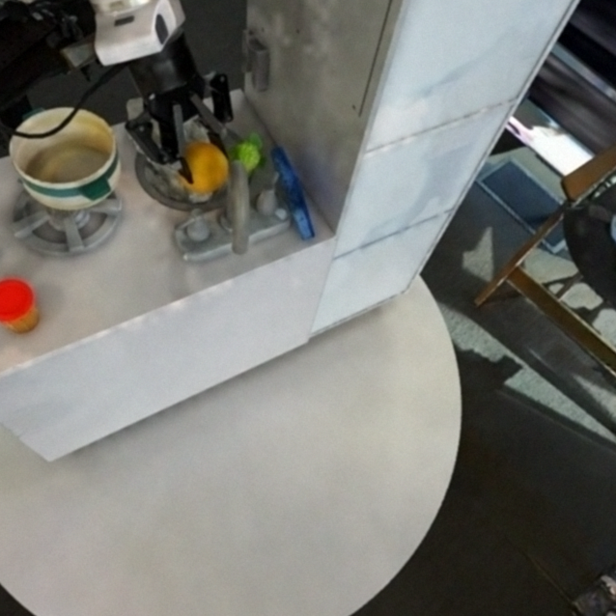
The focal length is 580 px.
What's the distance to the blue sponge located at x=293, y=181 from the camera position? Reply in plain English. Answer: As far as I can tell, the blue sponge located at x=293, y=181 is 755 mm from the camera.
Which is nearest the camera out of the point at x=187, y=360 and the green plush toy located at x=245, y=152? Reply in plain English. Answer: Between the point at x=187, y=360 and the green plush toy located at x=245, y=152, the one closer to the camera is the green plush toy located at x=245, y=152.
Depth to the orange yellow ball located at x=202, y=154, please. Reply in plain English. Answer: The orange yellow ball located at x=202, y=154 sits 724 mm from the camera.
